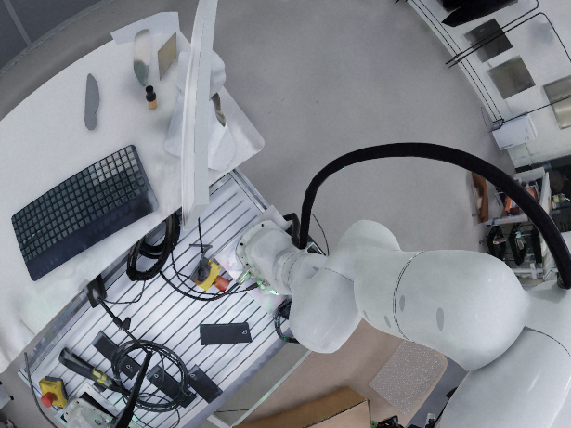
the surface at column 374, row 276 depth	29.9 centimeters
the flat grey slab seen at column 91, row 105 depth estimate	55.7 centimeters
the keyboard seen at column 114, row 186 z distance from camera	56.4 centimeters
